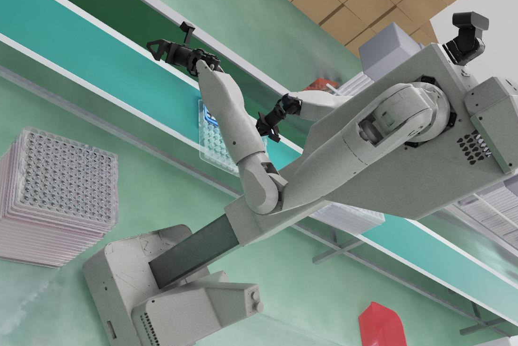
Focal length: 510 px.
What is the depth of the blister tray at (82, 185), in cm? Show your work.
Real span ≈ 37.2 cm
Opposite edges: (17, 164), (116, 187)
Span in the image = √((116 − 17)² + (187 − 164)²) = 102 px
Depth = focal length × real span / span in the image = 510 × 37.2 / 102 = 186.0 cm
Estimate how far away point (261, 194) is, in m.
1.399
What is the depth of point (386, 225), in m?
2.730
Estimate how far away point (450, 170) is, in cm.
130.6
